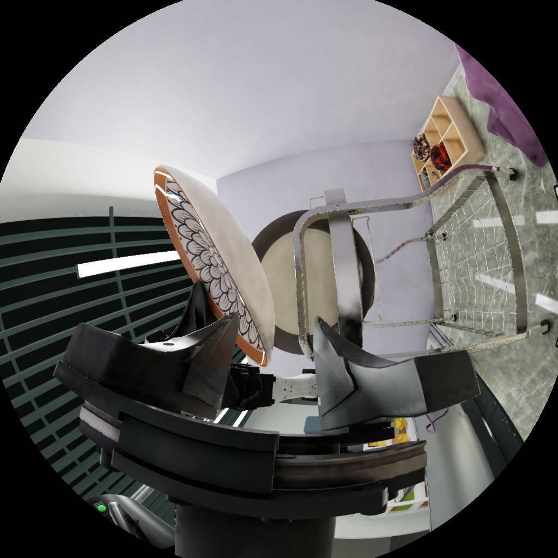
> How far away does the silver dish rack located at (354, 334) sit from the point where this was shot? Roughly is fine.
0.23m
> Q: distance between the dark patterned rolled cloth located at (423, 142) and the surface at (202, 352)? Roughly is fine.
0.65m
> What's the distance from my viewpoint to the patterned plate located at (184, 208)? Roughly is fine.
0.20m
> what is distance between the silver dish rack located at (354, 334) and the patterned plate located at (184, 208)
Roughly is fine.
0.25m
